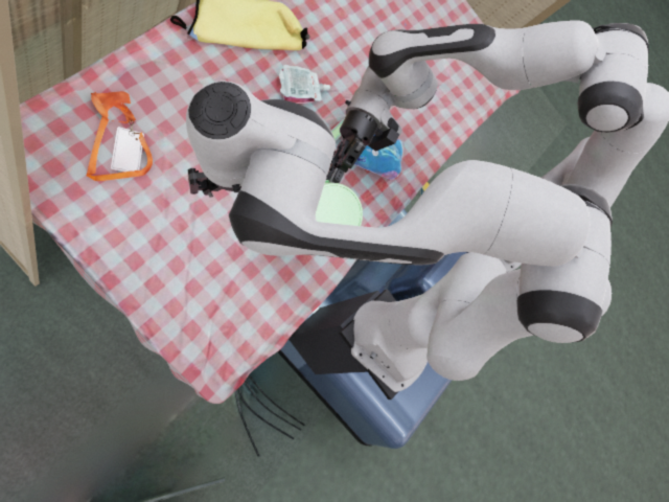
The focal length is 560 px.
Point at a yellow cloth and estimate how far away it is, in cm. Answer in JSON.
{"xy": [263, 19], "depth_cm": 137.9}
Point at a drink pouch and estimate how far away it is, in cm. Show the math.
Location: (301, 92)
Endpoints: (301, 68), (301, 103)
Apparent span = 103 - 68 = 35 px
Physical span ≈ 8.6 cm
Depth = focal length · physical span / apparent span = 560 · 8.6 / 35 = 137.6 cm
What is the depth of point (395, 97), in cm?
121.0
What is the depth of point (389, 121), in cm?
123.5
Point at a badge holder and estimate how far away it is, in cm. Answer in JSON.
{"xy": [124, 141], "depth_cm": 118.0}
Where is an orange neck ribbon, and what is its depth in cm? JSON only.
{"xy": [99, 99], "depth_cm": 117.1}
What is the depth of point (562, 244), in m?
0.640
